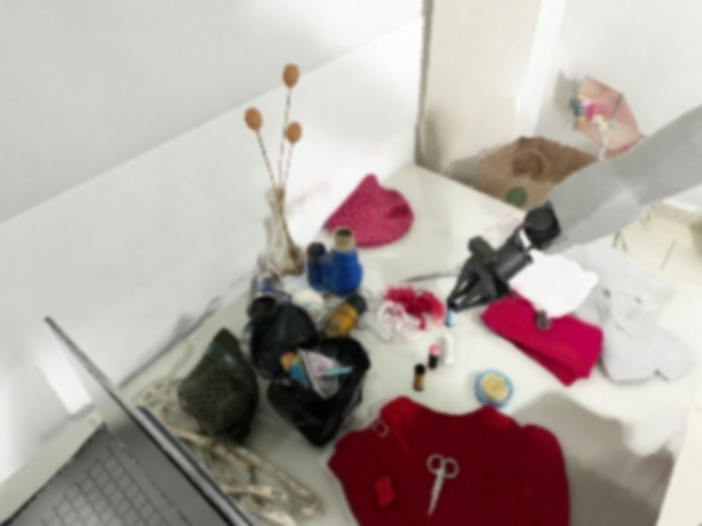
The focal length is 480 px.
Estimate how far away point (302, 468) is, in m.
0.742
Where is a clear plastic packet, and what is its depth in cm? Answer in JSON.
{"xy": [300, 363], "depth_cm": 73.3}
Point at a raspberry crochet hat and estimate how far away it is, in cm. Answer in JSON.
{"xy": [385, 209], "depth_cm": 118.2}
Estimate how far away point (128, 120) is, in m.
0.661
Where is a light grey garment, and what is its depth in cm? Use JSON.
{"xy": [636, 302], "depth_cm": 91.6}
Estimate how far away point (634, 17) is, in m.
1.991
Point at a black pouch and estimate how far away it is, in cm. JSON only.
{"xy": [268, 340], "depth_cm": 80.4}
